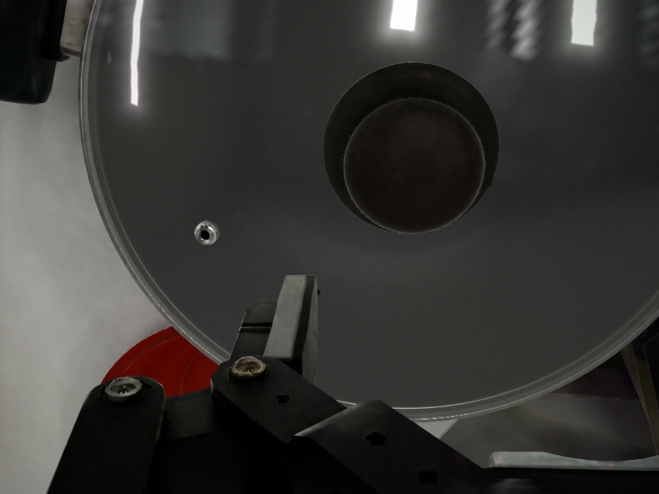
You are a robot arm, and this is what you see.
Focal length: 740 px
To grab pixel (47,469), do I steer left or right? -> Left.
How far must I push the gripper forward so the fingertips line up with pixel (86,320)? -> ~0.226m.
Give the straight-line distance between pixel (42,137) and the tool tip. -> ~0.306m.
To get pixel (86,320) straight ahead of the gripper, up or down in its camera view? -> Down.
Tell me the along-axis distance from the gripper's tips to pixel (47,469). -> ~0.225m.
My fingers vs pixel (86,320): how far apart, left to right? -> 0.194m to the left.
Which way in the onboard image, up or down, gets the tool pointing at pixel (47,469)? -> Down.
